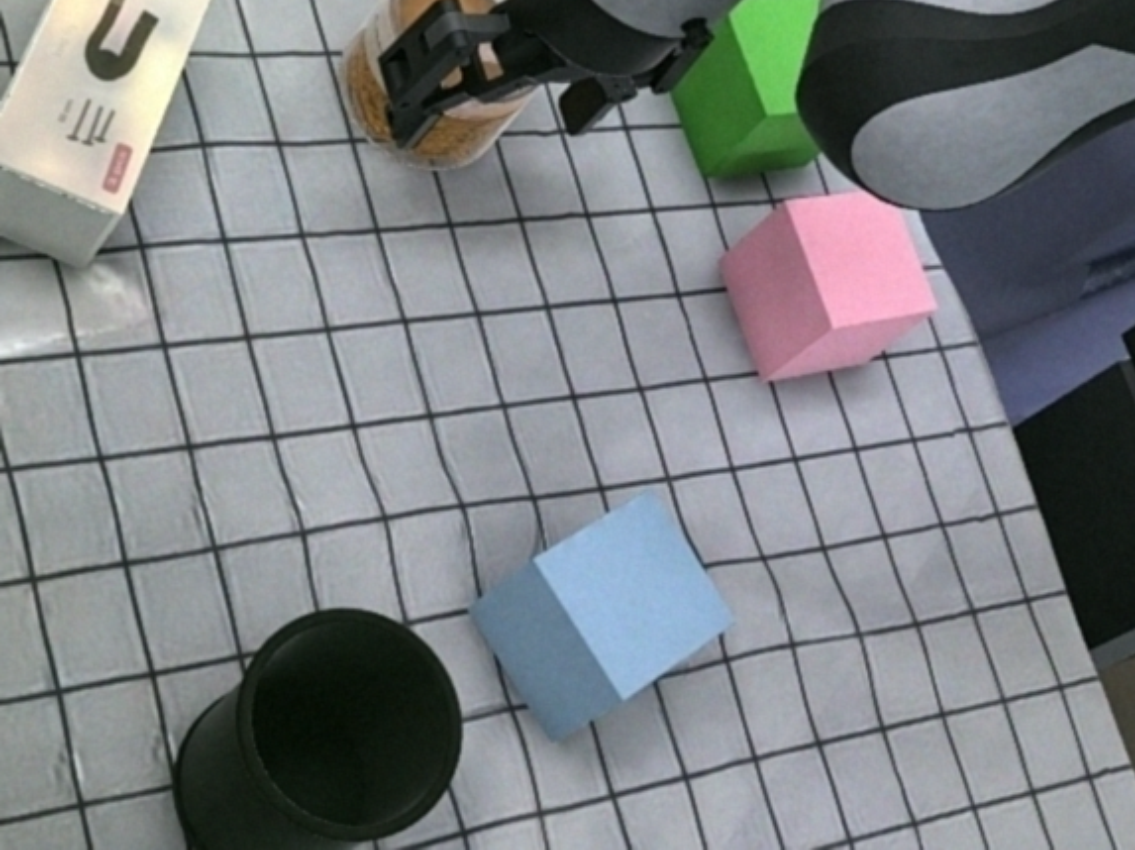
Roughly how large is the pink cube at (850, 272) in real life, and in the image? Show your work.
Actual size ≈ 9.6 cm
Endpoints: (737, 314), (914, 249)
Apparent size = sqrt((914 - 737)^2 + (314 - 249)^2) = 189 px
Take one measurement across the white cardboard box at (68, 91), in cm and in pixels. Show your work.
Actual size ≈ 6.2 cm
Endpoints: (16, 70), (158, 129)
Apparent size = sqrt((158 - 16)^2 + (129 - 70)^2) = 154 px
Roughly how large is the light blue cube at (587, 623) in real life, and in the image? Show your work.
Actual size ≈ 9.8 cm
Endpoints: (509, 673), (695, 556)
Apparent size = sqrt((695 - 509)^2 + (673 - 556)^2) = 220 px
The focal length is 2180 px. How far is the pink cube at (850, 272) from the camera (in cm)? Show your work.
Distance = focal length * actual size / apparent size = 2180 * 9.6 / 189 = 110.7 cm
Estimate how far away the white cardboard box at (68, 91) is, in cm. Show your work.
Distance = focal length * actual size / apparent size = 2180 * 6.2 / 154 = 87.8 cm
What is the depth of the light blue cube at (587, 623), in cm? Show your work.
Distance = focal length * actual size / apparent size = 2180 * 9.8 / 220 = 97.1 cm
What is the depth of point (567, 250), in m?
1.082
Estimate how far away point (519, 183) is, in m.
1.085
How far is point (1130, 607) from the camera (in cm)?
126.2
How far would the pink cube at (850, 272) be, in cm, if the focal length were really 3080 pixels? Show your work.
Distance = focal length * actual size / apparent size = 3080 * 9.6 / 189 = 156.4 cm
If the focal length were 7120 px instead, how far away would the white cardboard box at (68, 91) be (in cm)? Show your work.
Distance = focal length * actual size / apparent size = 7120 * 6.2 / 154 = 286.6 cm
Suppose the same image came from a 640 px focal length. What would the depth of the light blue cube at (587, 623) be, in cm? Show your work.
Distance = focal length * actual size / apparent size = 640 * 9.8 / 220 = 28.5 cm
